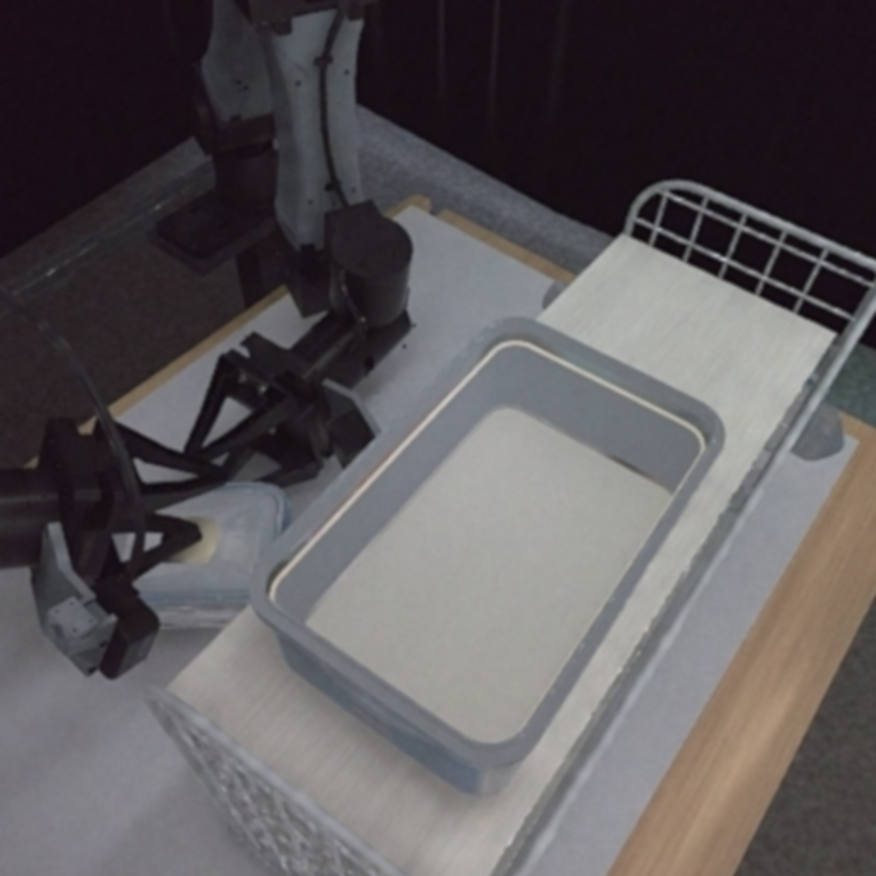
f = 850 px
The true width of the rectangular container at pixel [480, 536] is 12.3 cm.
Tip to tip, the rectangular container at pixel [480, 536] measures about 19.7 cm.
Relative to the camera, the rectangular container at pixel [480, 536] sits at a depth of 40.0 cm.
